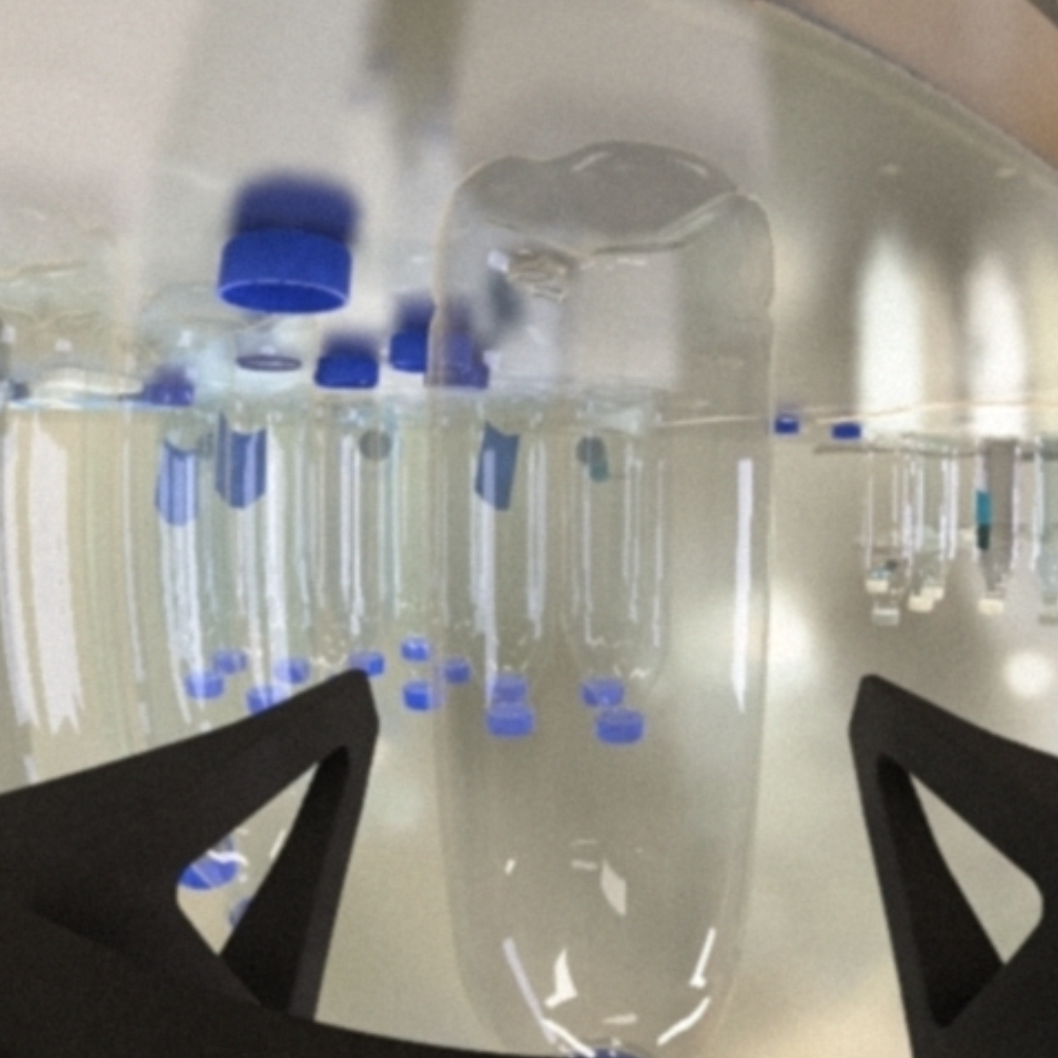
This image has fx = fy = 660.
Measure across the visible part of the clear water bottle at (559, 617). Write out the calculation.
True size ≈ 5.0 cm
Edges: (426, 616), (769, 620)
Apparent size = √((769 - 426)² + (620 - 616)²) = 343 px
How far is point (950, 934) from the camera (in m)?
0.074
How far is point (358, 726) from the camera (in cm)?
10.2
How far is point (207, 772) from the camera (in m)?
0.059
